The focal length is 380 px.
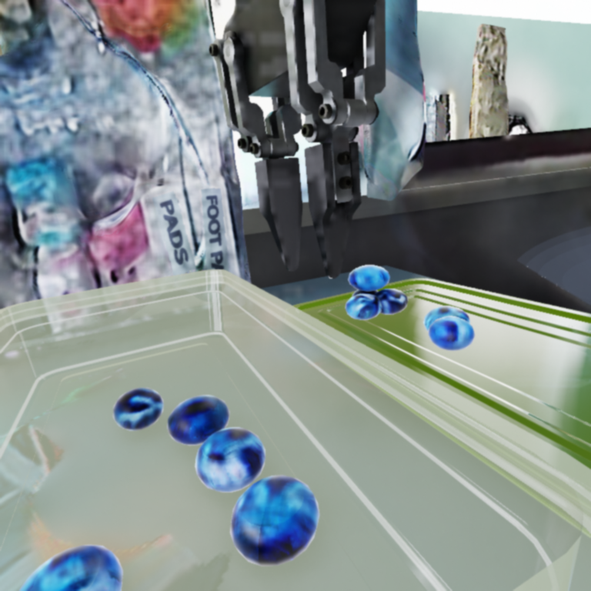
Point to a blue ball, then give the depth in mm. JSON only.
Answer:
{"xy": [147, 403], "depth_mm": 190}

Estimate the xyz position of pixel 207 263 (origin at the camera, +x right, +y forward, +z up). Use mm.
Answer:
(-84, 361, 30)

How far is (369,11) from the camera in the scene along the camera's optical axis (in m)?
0.146

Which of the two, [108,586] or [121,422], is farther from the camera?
[121,422]

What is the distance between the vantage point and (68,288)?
0.331m

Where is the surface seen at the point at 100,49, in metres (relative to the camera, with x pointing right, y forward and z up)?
(-0.158, 0.307, 0.199)

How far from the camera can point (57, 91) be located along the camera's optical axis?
1.034 feet

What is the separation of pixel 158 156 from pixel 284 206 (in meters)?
0.218

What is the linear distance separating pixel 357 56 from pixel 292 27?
1.29 inches

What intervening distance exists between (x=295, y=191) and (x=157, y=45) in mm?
233

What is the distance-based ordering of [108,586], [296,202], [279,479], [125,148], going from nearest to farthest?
1. [108,586]
2. [279,479]
3. [296,202]
4. [125,148]

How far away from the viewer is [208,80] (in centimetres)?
32.9

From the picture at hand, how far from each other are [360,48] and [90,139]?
26.5cm

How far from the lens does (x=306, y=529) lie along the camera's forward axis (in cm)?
11.2

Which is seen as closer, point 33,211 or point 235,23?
point 235,23

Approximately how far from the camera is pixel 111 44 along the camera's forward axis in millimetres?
306

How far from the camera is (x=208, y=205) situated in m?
0.347

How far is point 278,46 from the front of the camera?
6.31 inches
